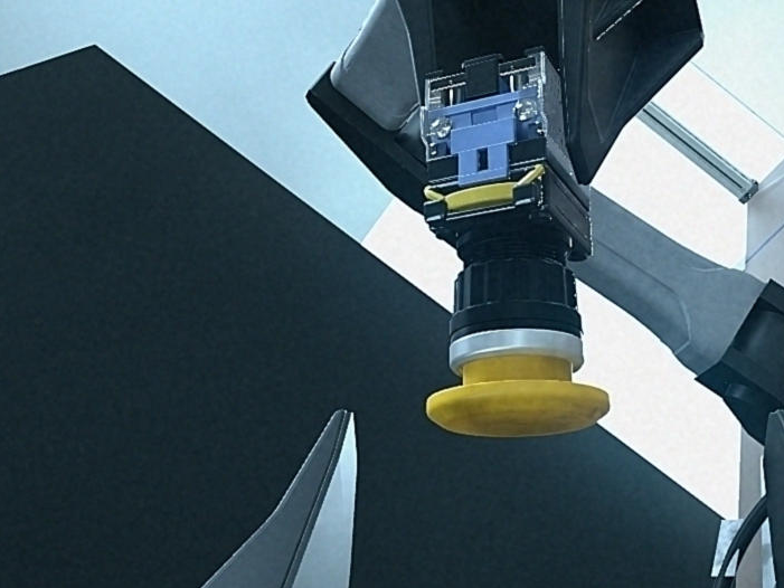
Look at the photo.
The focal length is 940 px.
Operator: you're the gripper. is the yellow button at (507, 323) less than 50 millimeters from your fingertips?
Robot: Yes.
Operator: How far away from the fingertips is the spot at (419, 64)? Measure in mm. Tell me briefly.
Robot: Distance from the fingertips to the spot at (419, 64): 100 millimeters.
